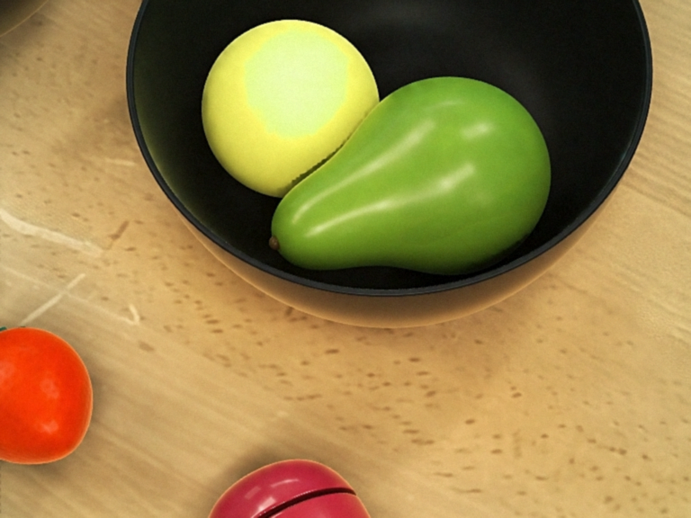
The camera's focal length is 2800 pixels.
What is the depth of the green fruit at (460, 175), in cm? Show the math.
Actual span ≈ 7.7 cm
Endpoints: (315, 170), (550, 179)
Apparent span = √((550 − 315)² + (179 − 170)²) = 235 px
Depth = focal length × actual span ÷ apparent span = 2800 × 7.7 ÷ 235 = 91.7 cm
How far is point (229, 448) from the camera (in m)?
0.916
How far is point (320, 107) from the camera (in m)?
0.913
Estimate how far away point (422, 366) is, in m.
0.927
